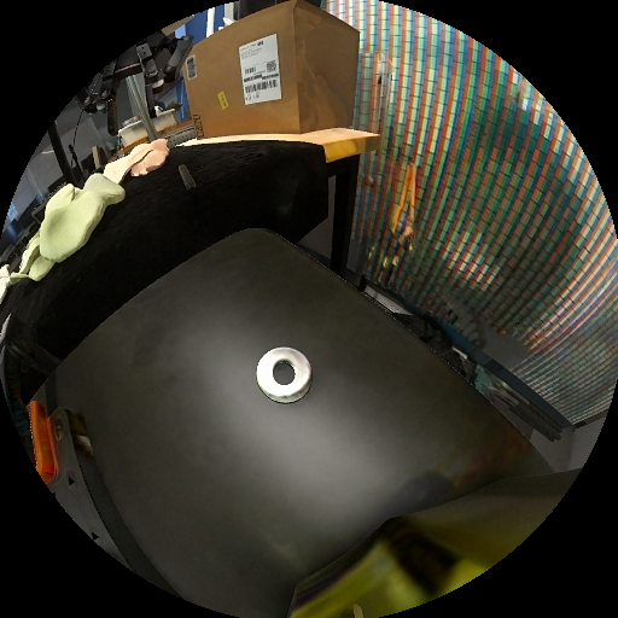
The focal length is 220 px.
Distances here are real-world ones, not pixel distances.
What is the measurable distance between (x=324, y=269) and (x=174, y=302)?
0.261ft

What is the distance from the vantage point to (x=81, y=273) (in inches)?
4.49

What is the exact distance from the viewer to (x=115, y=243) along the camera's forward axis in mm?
133

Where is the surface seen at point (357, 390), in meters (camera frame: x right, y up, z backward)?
(0.018, -0.029, -0.074)

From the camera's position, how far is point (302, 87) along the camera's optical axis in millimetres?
256

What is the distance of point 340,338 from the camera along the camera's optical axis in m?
0.086

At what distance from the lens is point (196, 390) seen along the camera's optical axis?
0.073 m

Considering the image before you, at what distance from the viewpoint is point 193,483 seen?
0.169ft

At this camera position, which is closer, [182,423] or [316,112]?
[182,423]

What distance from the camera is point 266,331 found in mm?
88

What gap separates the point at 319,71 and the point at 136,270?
0.485m

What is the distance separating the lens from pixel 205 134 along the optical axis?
1.423ft

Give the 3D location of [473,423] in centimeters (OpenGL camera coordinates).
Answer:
(6.6, -4.6, -6.1)

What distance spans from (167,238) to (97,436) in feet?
0.585

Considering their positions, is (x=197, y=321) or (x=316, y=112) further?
(x=316, y=112)

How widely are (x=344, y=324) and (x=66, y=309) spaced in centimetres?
23.4

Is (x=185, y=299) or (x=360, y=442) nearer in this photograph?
(x=360, y=442)
